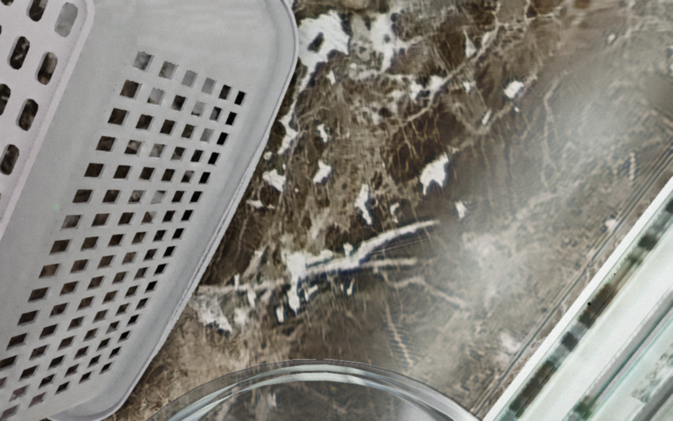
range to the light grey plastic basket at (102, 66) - 159 millimeters.
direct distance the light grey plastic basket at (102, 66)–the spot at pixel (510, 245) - 200 millimeters.
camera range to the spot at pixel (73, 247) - 191 millimeters.
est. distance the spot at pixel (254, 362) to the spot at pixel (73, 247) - 126 millimeters.
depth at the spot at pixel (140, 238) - 274 millimeters.
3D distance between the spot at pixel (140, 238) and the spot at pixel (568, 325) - 233 millimeters.
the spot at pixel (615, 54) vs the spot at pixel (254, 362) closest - The spot at pixel (615, 54).
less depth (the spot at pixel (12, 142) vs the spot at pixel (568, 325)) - The spot at pixel (12, 142).
